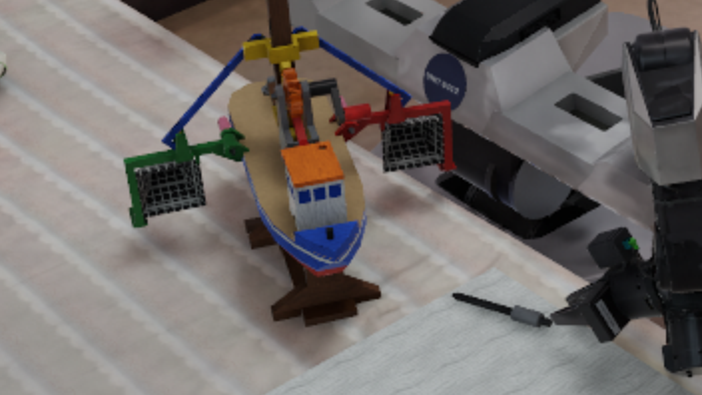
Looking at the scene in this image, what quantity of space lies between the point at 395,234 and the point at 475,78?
24.7cm

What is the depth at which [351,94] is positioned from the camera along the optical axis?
10.956ft

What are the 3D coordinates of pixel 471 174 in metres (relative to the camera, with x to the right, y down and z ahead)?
(0.158, -0.030, 2.519)

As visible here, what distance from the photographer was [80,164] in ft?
8.09

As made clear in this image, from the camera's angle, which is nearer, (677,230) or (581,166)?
(677,230)

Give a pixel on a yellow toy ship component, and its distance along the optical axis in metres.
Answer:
(310,40), 2.149 metres

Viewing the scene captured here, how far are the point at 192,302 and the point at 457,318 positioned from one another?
1.010ft

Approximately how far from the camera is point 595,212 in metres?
2.56

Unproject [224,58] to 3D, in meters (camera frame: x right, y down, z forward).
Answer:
(-0.228, -0.250, 3.477)

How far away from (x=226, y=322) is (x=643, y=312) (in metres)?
0.48

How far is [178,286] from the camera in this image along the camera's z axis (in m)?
2.23

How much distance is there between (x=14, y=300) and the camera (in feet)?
7.32

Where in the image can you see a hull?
(316, 250)

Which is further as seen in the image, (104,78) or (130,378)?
(104,78)

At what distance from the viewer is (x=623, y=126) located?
90.64 inches

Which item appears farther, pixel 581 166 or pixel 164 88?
pixel 164 88

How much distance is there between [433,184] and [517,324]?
55.6 centimetres

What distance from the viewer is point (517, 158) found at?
244.0 cm

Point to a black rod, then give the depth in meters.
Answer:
(537,318), 2.090 meters

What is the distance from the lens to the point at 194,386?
207.6cm
